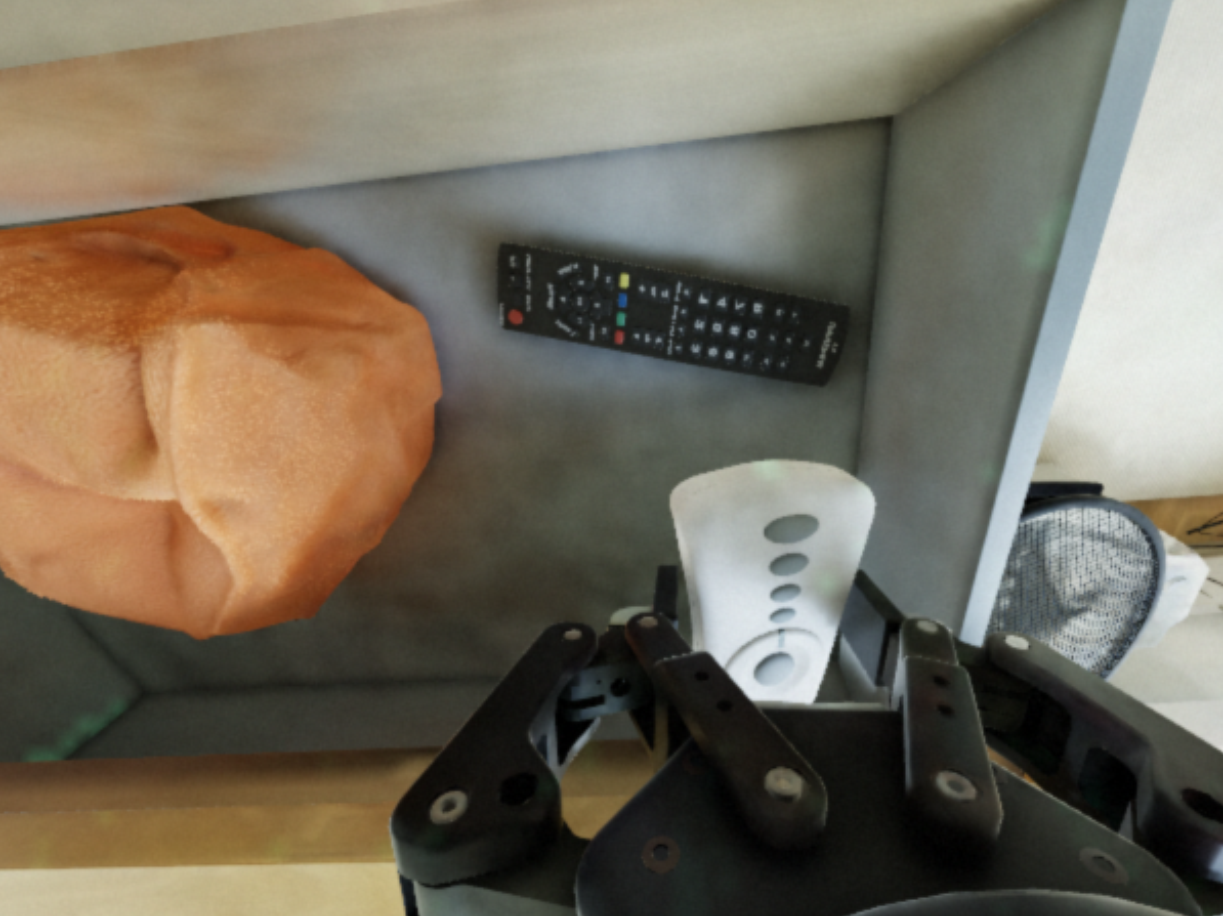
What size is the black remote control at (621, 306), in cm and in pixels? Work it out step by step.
Actual span ≈ 21.0 cm
Endpoints: (496, 283), (843, 348)
Span in pixels = √((843 - 496)² + (348 - 283)²) = 353 px
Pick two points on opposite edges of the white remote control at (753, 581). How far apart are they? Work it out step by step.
Actual span ≈ 5.2 cm
Endpoints: (686, 581), (852, 581)
Span in pixels = 852 - 686 = 166 px
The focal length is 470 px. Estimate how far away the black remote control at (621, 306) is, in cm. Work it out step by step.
Depth = focal length · actual span / span in pixels = 470 · 21.0 / 353 = 28.0 cm
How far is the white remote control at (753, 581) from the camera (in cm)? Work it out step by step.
Depth = focal length · actual span / span in pixels = 470 · 5.2 / 166 = 14.7 cm
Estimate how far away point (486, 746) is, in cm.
7.8
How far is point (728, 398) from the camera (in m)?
0.324
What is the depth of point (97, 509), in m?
0.228
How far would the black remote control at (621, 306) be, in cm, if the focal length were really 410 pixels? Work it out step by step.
Depth = focal length · actual span / span in pixels = 410 · 21.0 / 353 = 24.4 cm
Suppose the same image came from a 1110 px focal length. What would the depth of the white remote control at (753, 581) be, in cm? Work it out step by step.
Depth = focal length · actual span / span in pixels = 1110 · 5.2 / 166 = 34.8 cm
